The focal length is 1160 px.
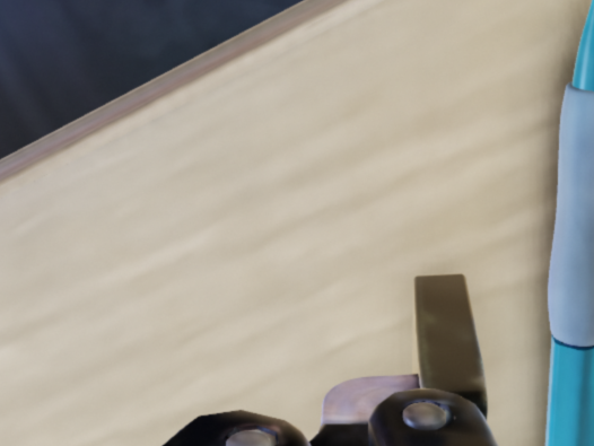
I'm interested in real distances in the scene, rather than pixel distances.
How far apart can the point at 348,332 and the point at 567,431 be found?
0.126ft

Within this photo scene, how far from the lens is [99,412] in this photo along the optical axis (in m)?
0.203

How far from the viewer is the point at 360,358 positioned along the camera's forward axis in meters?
0.195

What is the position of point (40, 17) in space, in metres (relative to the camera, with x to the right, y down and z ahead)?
(-0.217, -0.174, 0.983)

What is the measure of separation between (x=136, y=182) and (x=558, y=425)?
7.8 cm

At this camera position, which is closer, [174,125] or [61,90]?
[174,125]

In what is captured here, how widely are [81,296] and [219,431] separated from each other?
81 mm

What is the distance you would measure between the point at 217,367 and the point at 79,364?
0.077 ft

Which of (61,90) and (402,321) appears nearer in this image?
(402,321)

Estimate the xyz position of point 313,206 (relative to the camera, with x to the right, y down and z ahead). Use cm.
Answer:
(0.3, -0.3, 18.6)

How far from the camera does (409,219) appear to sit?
185mm

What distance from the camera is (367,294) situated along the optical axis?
19.1 cm

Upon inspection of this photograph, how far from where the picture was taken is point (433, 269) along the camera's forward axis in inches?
7.40

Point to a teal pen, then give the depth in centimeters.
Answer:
[588,270], 17.4 centimeters

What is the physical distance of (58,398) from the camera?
203mm

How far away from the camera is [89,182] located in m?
0.188

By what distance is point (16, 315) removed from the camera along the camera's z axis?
0.198 metres
